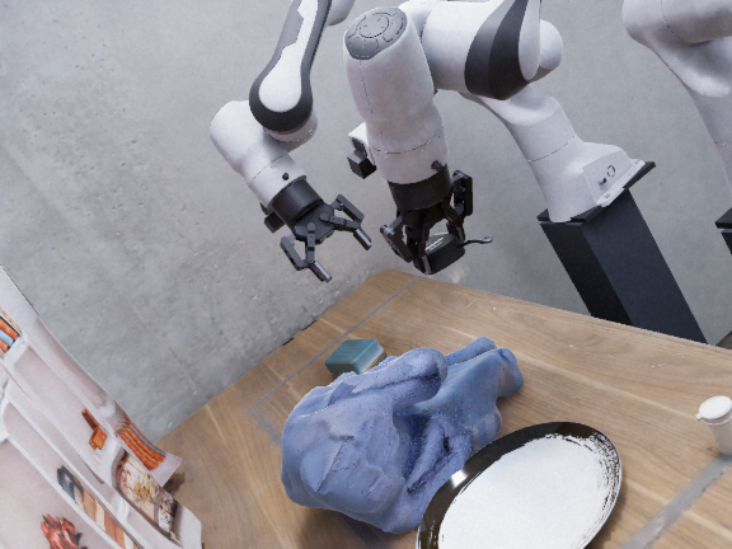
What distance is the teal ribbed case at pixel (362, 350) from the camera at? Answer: around 142.7 centimetres
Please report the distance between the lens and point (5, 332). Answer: around 110.5 centimetres
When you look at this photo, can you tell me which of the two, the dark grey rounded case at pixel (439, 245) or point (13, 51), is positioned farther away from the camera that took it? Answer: point (13, 51)
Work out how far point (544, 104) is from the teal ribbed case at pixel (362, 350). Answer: around 59.3 centimetres
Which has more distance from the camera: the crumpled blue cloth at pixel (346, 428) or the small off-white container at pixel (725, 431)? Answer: the crumpled blue cloth
